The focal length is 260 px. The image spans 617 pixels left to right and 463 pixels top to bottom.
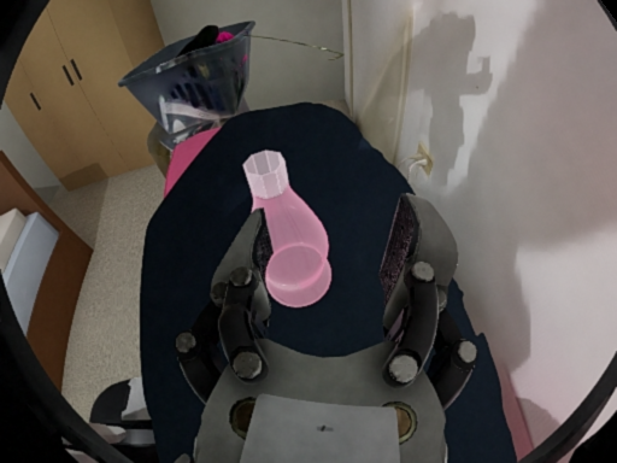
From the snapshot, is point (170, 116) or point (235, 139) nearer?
point (235, 139)

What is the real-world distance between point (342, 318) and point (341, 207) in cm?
14.1

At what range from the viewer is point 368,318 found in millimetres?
234

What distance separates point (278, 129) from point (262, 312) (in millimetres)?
409

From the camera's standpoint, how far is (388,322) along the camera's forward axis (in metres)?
0.104

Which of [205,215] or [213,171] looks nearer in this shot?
[205,215]

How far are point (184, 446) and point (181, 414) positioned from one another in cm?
3.5

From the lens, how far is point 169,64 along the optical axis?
442 millimetres

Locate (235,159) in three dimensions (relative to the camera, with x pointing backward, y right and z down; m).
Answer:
(-0.400, -0.120, -0.118)

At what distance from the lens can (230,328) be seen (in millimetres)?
67

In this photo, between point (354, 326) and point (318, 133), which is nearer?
point (354, 326)

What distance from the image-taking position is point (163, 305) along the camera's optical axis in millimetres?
255

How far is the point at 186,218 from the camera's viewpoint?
33.1cm

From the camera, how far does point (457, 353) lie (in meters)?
0.070

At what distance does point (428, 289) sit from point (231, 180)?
347mm

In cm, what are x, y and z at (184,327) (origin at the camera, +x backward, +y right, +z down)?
(-23.9, -13.2, 10.2)

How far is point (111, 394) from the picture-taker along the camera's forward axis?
1.715 ft
